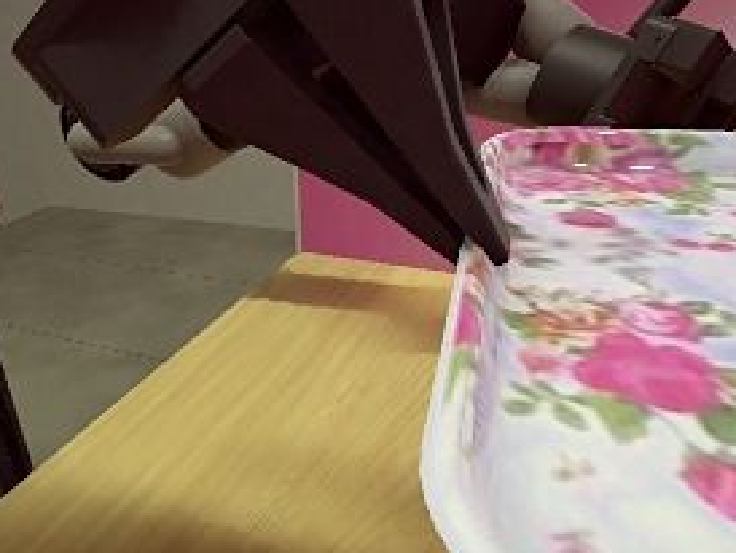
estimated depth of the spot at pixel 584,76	354 mm
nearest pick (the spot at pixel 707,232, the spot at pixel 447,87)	the spot at pixel 447,87
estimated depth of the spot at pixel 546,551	85 mm
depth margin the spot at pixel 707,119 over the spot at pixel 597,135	91 mm
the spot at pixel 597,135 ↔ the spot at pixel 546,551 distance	191 mm
